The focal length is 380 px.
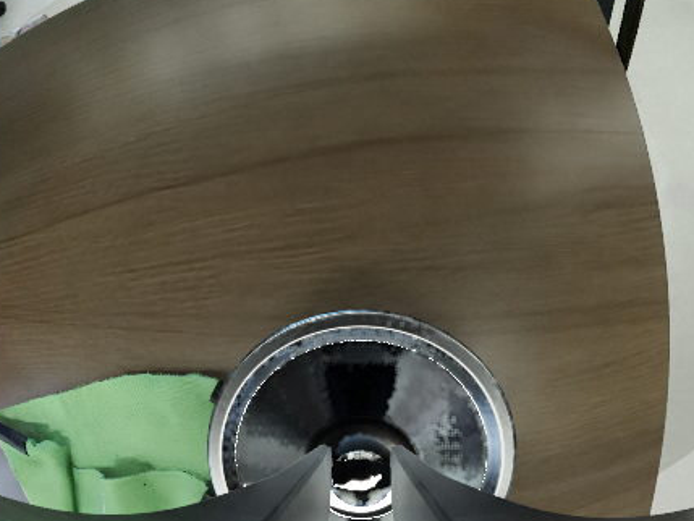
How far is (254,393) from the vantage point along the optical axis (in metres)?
0.112

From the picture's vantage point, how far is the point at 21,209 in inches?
6.66

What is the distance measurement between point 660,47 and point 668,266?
30.03 inches

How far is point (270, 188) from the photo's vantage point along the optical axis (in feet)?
0.528

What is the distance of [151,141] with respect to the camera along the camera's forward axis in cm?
16.5

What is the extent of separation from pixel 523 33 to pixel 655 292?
15.1 centimetres

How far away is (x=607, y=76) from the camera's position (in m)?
0.155

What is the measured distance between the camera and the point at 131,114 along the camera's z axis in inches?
6.57

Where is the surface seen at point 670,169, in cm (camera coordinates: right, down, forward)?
(95.9, -27.5, 82.3)

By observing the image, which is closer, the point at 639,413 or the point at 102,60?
the point at 639,413

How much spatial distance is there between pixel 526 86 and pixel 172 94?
175mm

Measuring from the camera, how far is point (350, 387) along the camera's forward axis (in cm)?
10.9

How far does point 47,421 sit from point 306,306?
173mm

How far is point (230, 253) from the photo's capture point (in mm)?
161

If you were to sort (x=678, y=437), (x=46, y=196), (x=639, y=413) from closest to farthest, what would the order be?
(x=639, y=413) → (x=46, y=196) → (x=678, y=437)

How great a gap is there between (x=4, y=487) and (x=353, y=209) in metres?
0.318

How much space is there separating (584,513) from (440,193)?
0.616 ft

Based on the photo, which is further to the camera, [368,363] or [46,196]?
[46,196]

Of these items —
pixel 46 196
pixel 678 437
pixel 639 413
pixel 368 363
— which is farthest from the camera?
pixel 678 437

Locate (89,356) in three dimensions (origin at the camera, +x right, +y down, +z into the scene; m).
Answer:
(-0.133, 0.049, 0.162)

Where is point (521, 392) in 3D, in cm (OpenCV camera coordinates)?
(7.8, 5.9, 15.1)

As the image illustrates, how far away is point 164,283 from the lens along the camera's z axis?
0.530ft

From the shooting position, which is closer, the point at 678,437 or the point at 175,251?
the point at 175,251
